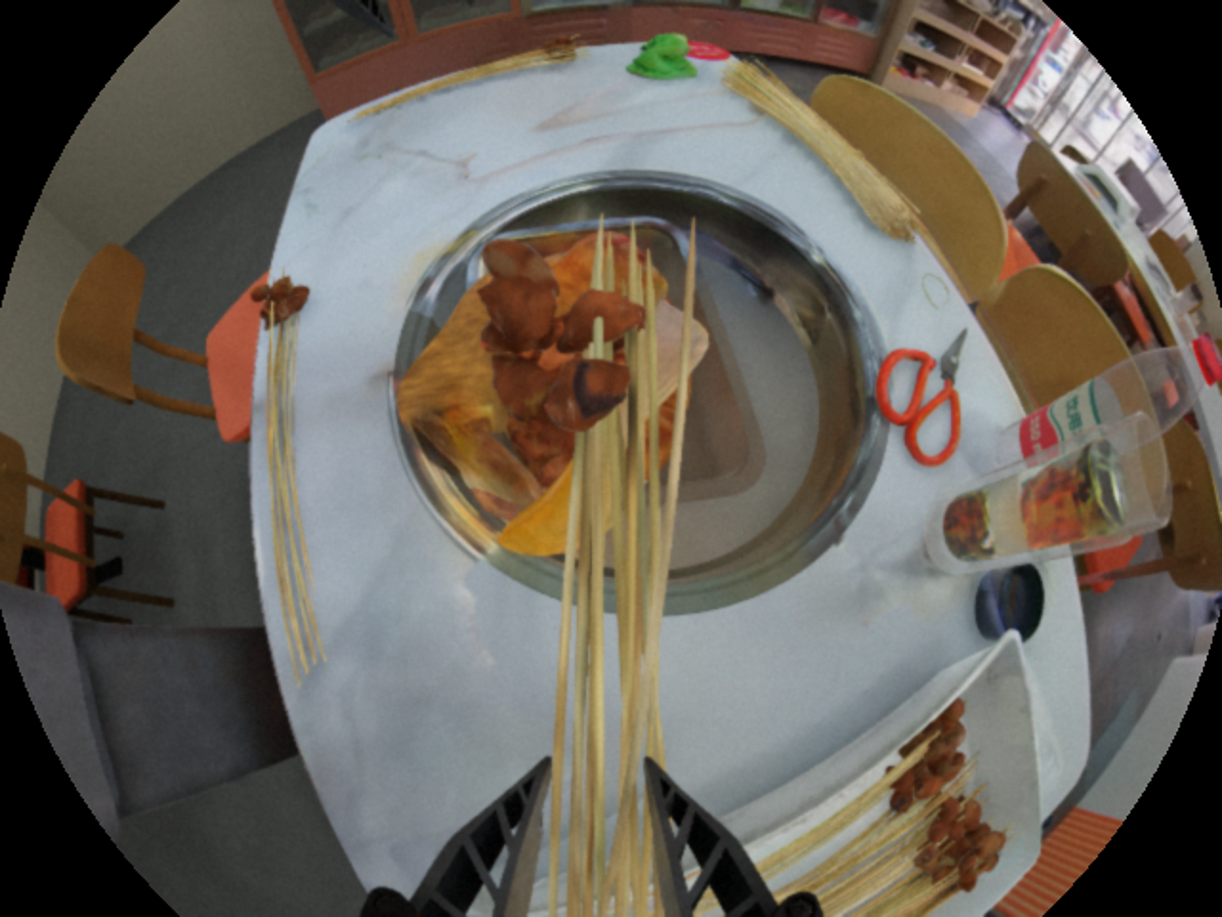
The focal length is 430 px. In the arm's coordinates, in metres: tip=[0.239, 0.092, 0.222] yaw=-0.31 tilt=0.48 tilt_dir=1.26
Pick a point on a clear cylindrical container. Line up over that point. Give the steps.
Clear cylindrical container: at (1077, 516)
Spot straight below the gripper: (604, 671)
Error right in the picture ≈ 0.237 m
Error up in the picture ≈ 0.061 m
Picture right, in the arm's axes = (cos(yaw), sin(yaw)) = (cos(-0.31), sin(-0.31)) = (0.952, -0.305)
Picture up, in the arm's axes = (-sin(yaw), cos(yaw)) = (0.305, 0.952)
Move = error right × picture right + error up × picture up = 0.237 × (0.952, -0.305) + 0.061 × (0.305, 0.952) = (0.244, -0.014) m
Target = tip + move = (0.239, 0.092) + (0.244, -0.014) = (0.483, 0.078) m
Distance to move = √(0.244² + (-0.014)²) = 0.244 m
Lined up before moving (within 0.02 m)? 0.244 ≥ 0.02, so no
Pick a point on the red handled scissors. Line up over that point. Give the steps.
Red handled scissors: at (928, 363)
Spot straight below the gripper: (604, 671)
Error right in the picture ≈ 0.269 m
Error up in the picture ≈ 0.212 m
Picture right, in the arm's axes = (cos(yaw), sin(yaw)) = (cos(-0.31), sin(-0.31)) = (0.952, -0.305)
Picture up, in the arm's axes = (-sin(yaw), cos(yaw)) = (0.305, 0.952)
Move = error right × picture right + error up × picture up = 0.269 × (0.952, -0.305) + 0.212 × (0.305, 0.952) = (0.321, 0.120) m
Target = tip + move = (0.239, 0.092) + (0.321, 0.120) = (0.560, 0.212) m
Distance to move = √(0.321² + 0.120²) = 0.343 m
Lined up before moving (within 0.02 m)? 0.343 ≥ 0.02, so no
